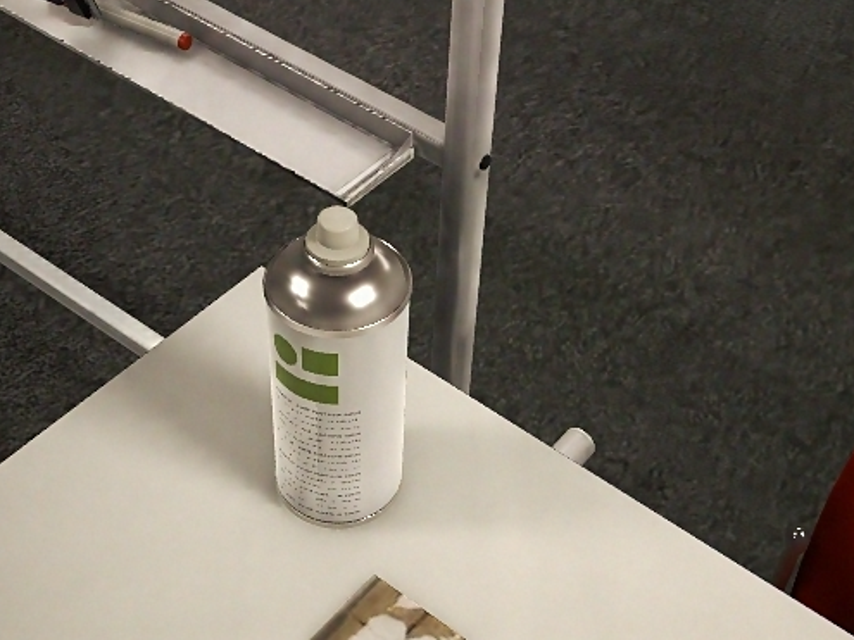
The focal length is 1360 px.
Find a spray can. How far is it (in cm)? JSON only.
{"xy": [349, 461], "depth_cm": 64.1}
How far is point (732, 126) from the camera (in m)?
2.137
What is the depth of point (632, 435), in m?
1.680
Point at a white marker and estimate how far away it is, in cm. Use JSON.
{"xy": [159, 31], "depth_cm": 106.2}
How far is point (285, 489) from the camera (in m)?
0.676
